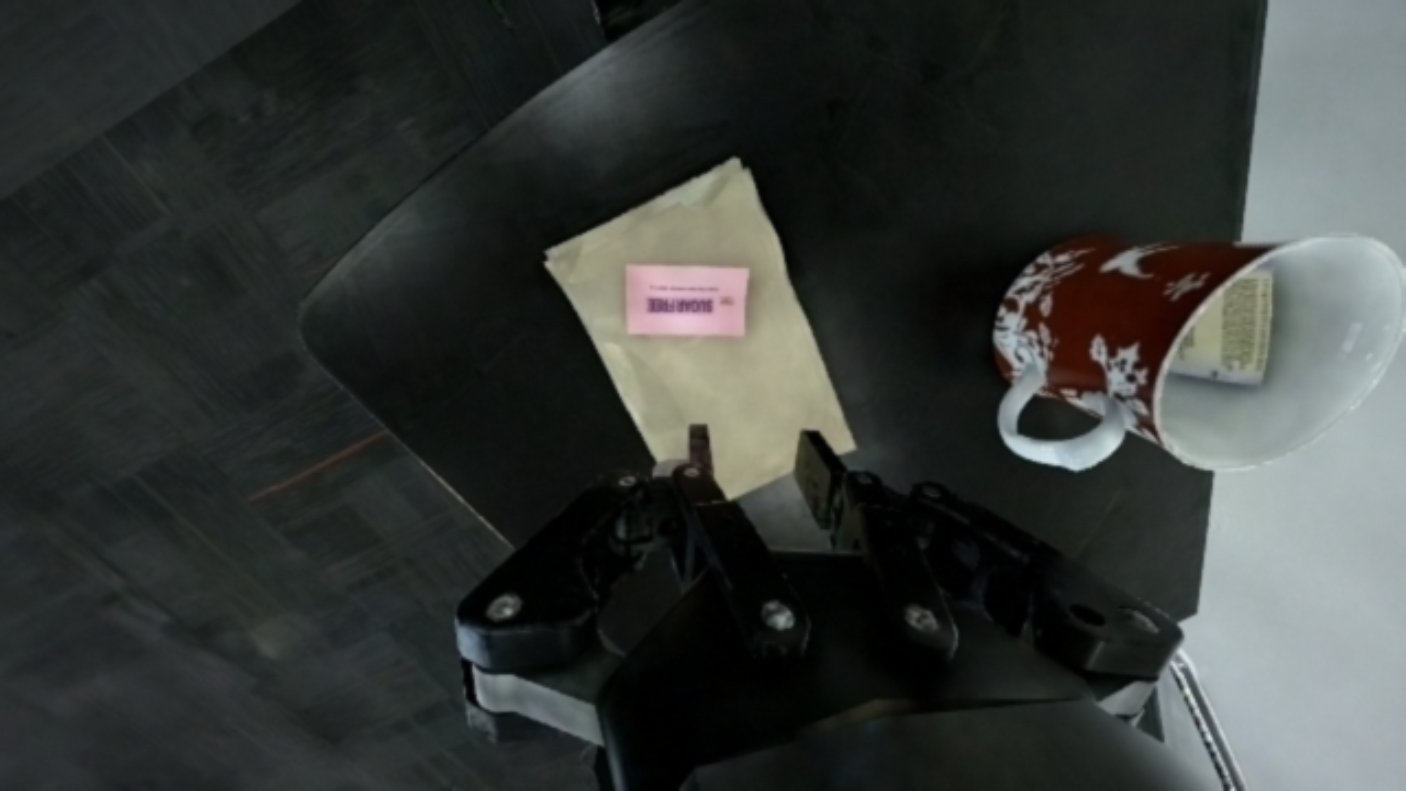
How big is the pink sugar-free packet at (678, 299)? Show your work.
Actual size ≈ 6.1 cm
Endpoints: (626, 298), (744, 301)
Size in the image = √((744 − 626)² + (301 − 298)²) = 118 px
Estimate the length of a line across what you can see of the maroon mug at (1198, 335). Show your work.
Actual size ≈ 9.2 cm
Endpoints: (1198, 241), (1200, 467)
Size in the image = √((1200 − 1198)² + (467 − 241)²) = 226 px
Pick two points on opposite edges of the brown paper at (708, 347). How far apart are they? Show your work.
Actual size ≈ 16.3 cm
Endpoints: (653, 215), (765, 483)
Size in the image = √((765 − 653)² + (483 − 215)²) = 290 px
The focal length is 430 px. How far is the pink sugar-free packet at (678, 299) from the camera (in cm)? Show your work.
Depth = focal length × actual size ÷ size in the image = 430 × 6.1 ÷ 118 = 22.2 cm
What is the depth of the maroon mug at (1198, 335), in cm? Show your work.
Depth = focal length × actual size ÷ size in the image = 430 × 9.2 ÷ 226 = 17.5 cm
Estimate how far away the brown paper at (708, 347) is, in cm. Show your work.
Depth = focal length × actual size ÷ size in the image = 430 × 16.3 ÷ 290 = 24.2 cm
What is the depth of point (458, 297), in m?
0.22
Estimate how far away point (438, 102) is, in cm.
102.0
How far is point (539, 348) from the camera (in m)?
0.24
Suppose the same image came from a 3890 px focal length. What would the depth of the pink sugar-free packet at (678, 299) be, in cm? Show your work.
Depth = focal length × actual size ÷ size in the image = 3890 × 6.1 ÷ 118 = 201.1 cm
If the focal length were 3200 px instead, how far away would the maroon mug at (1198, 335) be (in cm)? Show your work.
Depth = focal length × actual size ÷ size in the image = 3200 × 9.2 ÷ 226 = 130.3 cm
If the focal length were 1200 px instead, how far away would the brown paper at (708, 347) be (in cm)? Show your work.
Depth = focal length × actual size ÷ size in the image = 1200 × 16.3 ÷ 290 = 67.4 cm
